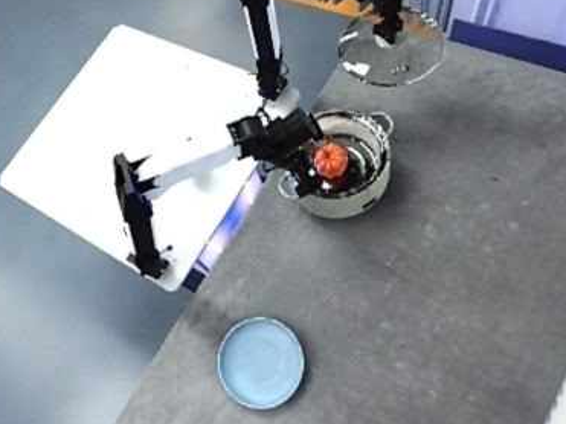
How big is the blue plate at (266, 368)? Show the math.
Real size ≈ 19.9 cm
Edge pixels: (260, 317), (260, 408)
Size in pixels = 408 − 317 = 91 px
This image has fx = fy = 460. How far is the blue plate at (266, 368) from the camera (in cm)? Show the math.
Depth = focal length × real size / size in pixels = 460 × 19.9 / 91 = 100.6 cm
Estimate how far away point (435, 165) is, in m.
1.14
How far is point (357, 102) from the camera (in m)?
1.25
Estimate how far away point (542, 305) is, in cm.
96.6
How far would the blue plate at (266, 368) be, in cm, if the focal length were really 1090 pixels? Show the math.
Depth = focal length × real size / size in pixels = 1090 × 19.9 / 91 = 238.4 cm
